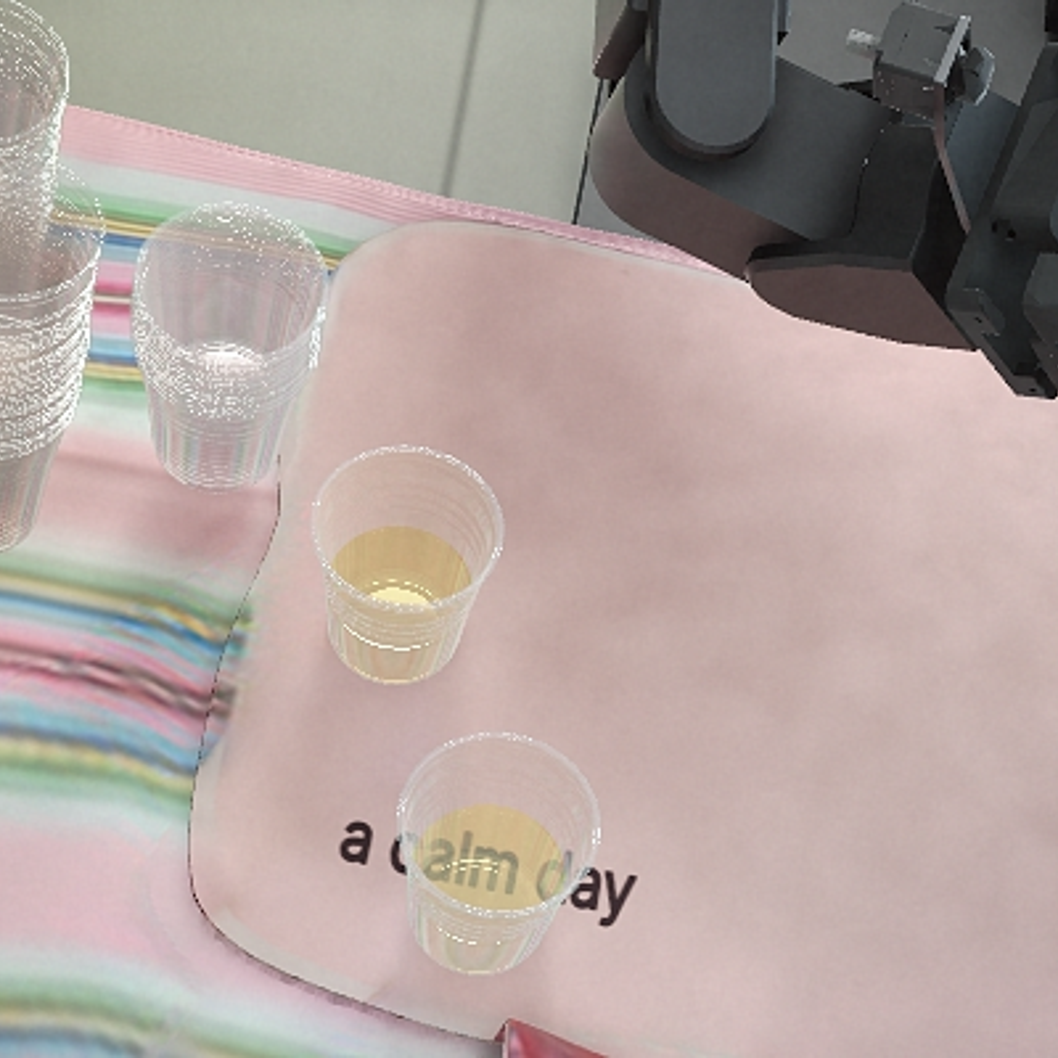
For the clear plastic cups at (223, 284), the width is 67 mm.
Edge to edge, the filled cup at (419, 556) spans 63 mm.
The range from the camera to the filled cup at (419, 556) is 1019 mm.
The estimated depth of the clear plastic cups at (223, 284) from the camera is 1022 mm.
